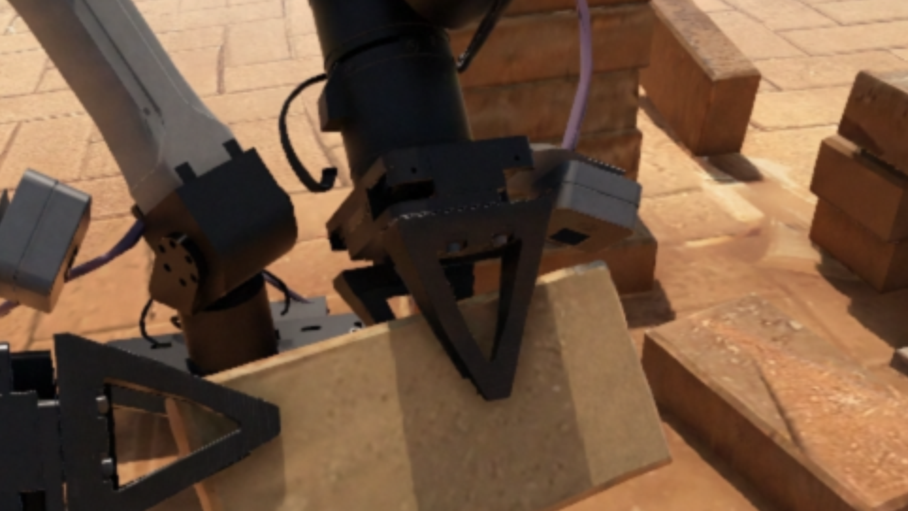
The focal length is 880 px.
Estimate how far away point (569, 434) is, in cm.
37.5
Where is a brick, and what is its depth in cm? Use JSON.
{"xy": [696, 91], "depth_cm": 90.3}
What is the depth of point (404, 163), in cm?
33.6
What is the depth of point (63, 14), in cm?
49.8
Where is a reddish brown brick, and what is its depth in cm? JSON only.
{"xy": [884, 476], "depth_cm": 48.7}
